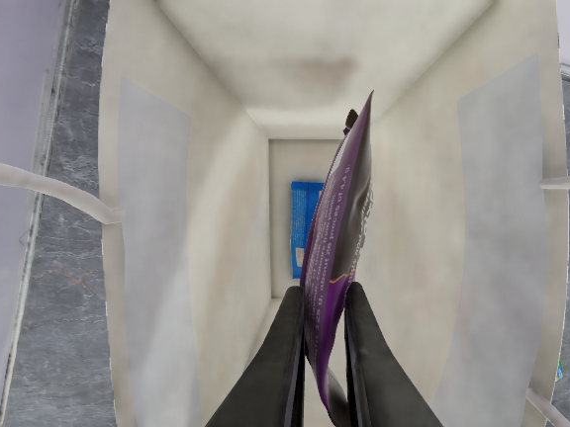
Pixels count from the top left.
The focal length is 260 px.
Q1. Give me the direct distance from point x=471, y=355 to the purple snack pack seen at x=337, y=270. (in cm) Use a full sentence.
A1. In the real scene, point x=471, y=355 and the purple snack pack seen at x=337, y=270 are separated by 8.3 centimeters, point to point.

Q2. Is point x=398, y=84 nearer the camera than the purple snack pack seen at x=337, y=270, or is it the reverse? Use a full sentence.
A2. Comparing point x=398, y=84 and the purple snack pack seen at x=337, y=270, the smaller distance from the camera belongs to the purple snack pack seen at x=337, y=270.

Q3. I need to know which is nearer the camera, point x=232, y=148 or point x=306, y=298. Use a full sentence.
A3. Point x=232, y=148 and point x=306, y=298 differ in depth, and the closer of them is point x=306, y=298.

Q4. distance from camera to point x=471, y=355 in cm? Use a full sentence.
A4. Point x=471, y=355 sits 10.5 centimeters from the camera.

